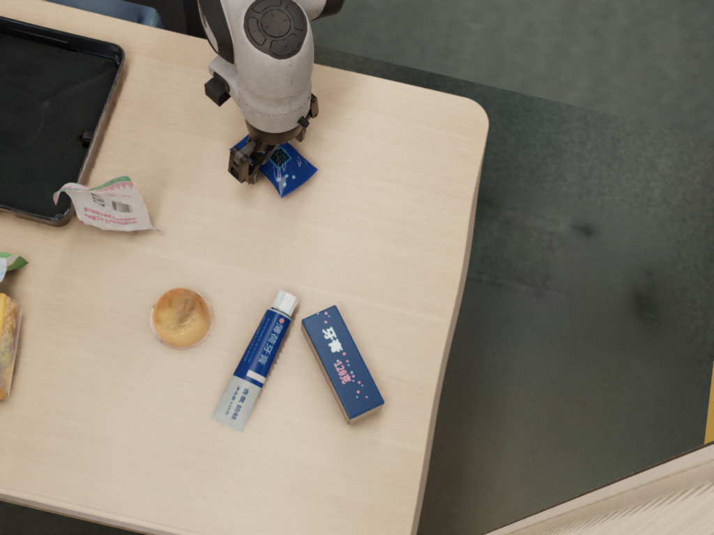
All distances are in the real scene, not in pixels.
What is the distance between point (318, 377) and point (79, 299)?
0.331m

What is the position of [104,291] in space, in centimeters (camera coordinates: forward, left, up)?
(135.1, 33.3, -3.2)

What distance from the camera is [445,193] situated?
143.7cm

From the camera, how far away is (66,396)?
4.269 feet

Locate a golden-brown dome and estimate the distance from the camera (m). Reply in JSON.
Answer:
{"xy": [190, 328], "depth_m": 1.299}

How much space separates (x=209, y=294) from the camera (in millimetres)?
1361

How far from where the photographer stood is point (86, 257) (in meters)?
1.364

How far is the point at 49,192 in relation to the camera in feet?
4.542

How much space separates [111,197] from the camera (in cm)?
130.1

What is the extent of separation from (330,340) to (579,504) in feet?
2.266

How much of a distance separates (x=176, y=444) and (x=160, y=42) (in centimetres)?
58.2

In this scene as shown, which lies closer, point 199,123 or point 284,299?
point 284,299

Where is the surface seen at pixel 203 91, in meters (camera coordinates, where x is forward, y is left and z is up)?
(1.459, 0.218, 0.250)

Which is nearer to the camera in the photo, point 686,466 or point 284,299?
point 686,466

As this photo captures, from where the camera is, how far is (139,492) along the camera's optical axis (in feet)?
4.165

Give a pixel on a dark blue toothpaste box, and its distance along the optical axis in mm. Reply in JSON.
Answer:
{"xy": [329, 331], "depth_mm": 1313}

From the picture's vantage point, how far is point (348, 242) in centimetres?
140.1

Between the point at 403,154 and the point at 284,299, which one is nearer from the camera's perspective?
the point at 284,299

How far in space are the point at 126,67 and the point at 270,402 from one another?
1.731 feet
